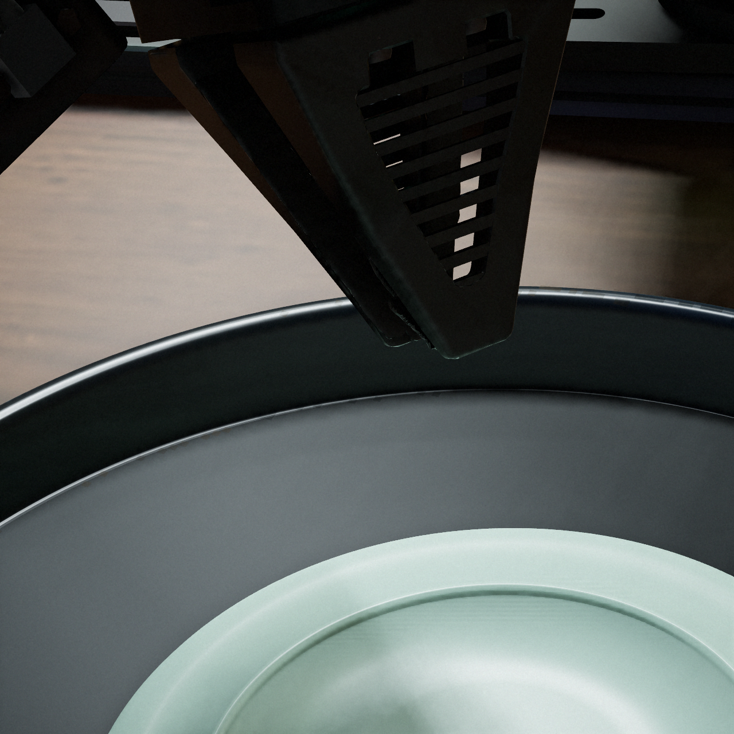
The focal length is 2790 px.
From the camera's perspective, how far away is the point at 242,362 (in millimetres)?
713

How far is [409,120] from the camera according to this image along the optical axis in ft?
1.921

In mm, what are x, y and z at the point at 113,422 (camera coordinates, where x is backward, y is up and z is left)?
(-704, -14, 64)

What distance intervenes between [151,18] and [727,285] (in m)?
0.244

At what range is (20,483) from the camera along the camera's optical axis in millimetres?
694

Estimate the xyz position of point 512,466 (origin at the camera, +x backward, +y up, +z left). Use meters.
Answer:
(-0.696, -0.025, -0.036)

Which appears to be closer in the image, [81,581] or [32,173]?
[81,581]

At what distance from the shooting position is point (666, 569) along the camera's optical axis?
62.5cm

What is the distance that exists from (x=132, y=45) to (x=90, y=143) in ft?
0.106

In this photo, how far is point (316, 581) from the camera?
63.2 centimetres

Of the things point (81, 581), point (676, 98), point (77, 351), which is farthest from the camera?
point (676, 98)

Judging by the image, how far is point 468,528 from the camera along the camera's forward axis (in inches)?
26.75

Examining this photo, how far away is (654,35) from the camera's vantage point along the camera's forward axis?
794 millimetres

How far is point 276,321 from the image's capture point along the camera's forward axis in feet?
2.339

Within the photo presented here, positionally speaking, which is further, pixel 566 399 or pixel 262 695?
pixel 566 399

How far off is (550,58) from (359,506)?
178 mm

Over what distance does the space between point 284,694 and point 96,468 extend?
0.121 metres

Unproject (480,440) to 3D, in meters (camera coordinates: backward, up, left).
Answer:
(-0.705, -0.019, -0.029)

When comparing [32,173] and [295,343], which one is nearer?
[295,343]

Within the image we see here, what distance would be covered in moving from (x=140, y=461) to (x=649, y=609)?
154 mm

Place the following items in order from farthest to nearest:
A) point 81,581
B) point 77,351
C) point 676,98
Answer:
1. point 676,98
2. point 77,351
3. point 81,581

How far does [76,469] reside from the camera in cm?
70.2

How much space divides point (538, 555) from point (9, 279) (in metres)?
0.210
